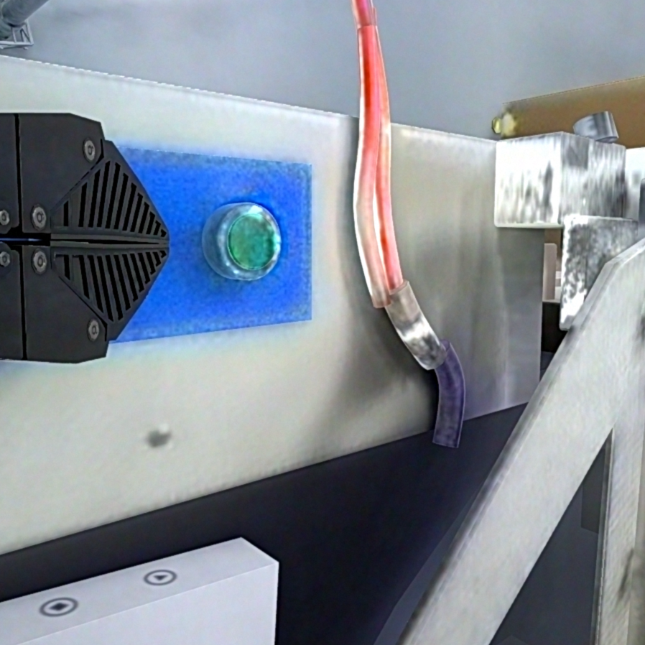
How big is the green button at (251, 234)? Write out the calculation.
Physical size ≈ 2.2 cm
Opposite edges: (251, 213), (251, 269)
Apparent size = 269 − 213 = 56 px
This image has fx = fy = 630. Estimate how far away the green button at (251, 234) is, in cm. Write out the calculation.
Depth = focal length × physical size ÷ apparent size = 630 × 2.2 ÷ 56 = 24.8 cm
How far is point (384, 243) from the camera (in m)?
0.297
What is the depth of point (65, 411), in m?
0.216
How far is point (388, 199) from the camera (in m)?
0.295
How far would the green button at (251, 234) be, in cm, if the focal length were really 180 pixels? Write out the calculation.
Depth = focal length × physical size ÷ apparent size = 180 × 2.2 ÷ 56 = 7.1 cm
